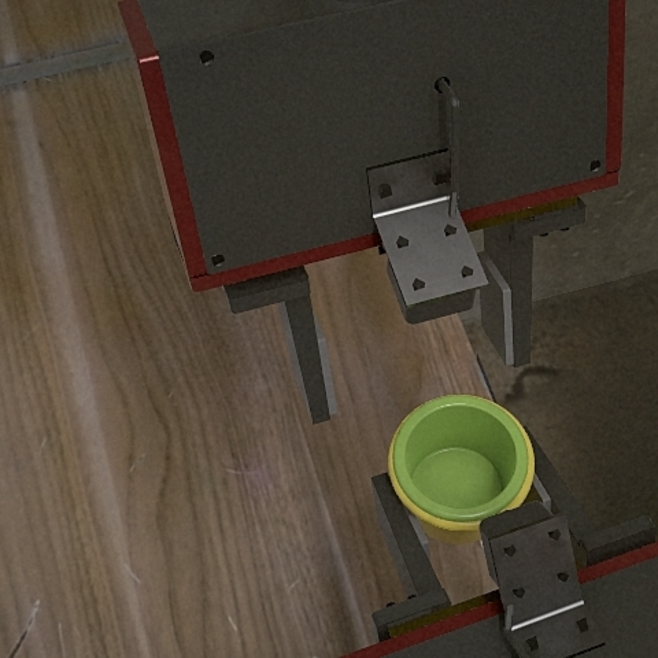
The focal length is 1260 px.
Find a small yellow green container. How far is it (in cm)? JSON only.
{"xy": [436, 532], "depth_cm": 48.8}
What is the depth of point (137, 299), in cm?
73.9
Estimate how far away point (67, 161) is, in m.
0.791
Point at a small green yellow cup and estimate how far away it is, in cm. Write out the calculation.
Position in the image: (464, 468)
Edges: (414, 412), (507, 505)
Apparent size = sqrt((507 - 414)^2 + (505 - 412)^2) = 132 px
Real size ≈ 5.1 cm
Depth = focal length * real size / apparent size = 1260 * 5.1 / 132 = 48.7 cm
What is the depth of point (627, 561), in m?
0.438
